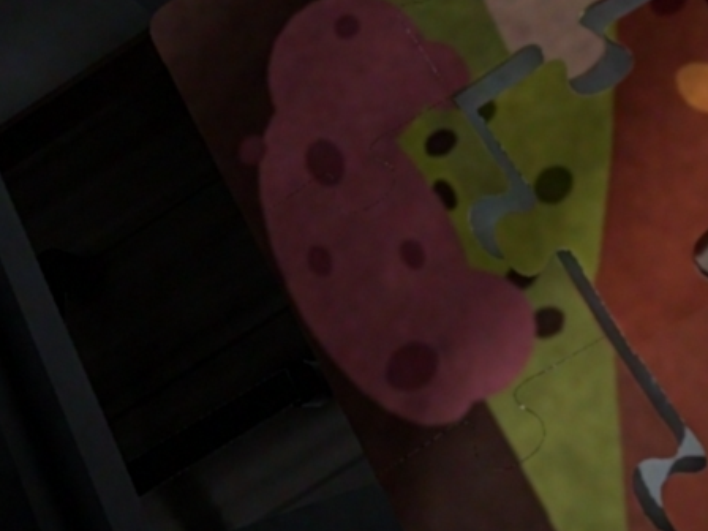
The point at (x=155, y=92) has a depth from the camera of 104cm.
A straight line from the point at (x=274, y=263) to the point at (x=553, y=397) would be 6cm long.
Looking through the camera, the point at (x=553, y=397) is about 15cm away.
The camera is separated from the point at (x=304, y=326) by 16cm.
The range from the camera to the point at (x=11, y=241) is 18cm.
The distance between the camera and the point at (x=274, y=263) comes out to 17cm.
